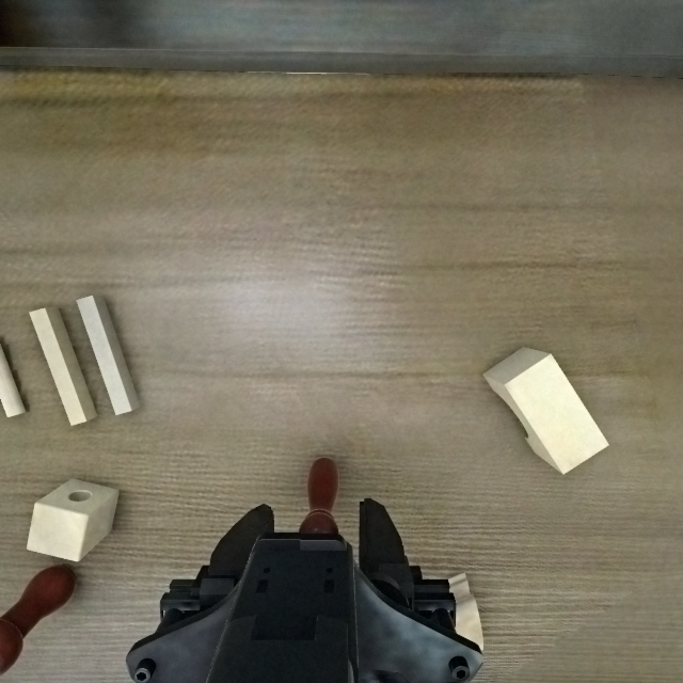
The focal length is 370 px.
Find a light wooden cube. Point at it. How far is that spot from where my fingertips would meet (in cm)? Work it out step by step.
Where the fingertips would meet: pixel (317, 529), depth ~ 17.2 cm
Light wooden cube: pixel (90, 506), depth ~ 20.8 cm
Ahead = object depth - fingertip depth = 20.8 - 17.2 = 3.6 cm
Right of the fingertips ~ -13.1 cm
Down from the fingertips ~ 0.5 cm
Distance = sqrt(ahead**2 + right**2 + down**2) = sqrt(3.6**2 + (-13.1)**2 + 0.5**2) = 13.6 cm
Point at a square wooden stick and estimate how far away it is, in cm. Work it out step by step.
Location: (92, 319)
Edge pixels: (89, 296), (128, 411)
Size in the image = sqrt((128 - 89)**2 + (411 - 296)**2) = 121 px
Real size ~ 6.9 cm
Distance from the camera = focal length * real size / size in the image = 370 * 6.9 / 121 = 21.1 cm
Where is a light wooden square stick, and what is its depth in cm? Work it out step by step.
Location: (75, 379)
Edge pixels: (43, 308), (84, 421)
Size in the image = sqrt((84 - 43)**2 + (421 - 308)**2) = 120 px
Real size ~ 6.8 cm
Distance from the camera = focal length * real size / size in the image = 370 * 6.8 / 120 = 21.0 cm
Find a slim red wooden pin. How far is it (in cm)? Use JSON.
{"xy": [321, 498], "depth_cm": 18.5}
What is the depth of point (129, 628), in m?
0.240
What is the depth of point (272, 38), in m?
0.204
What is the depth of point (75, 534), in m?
0.202
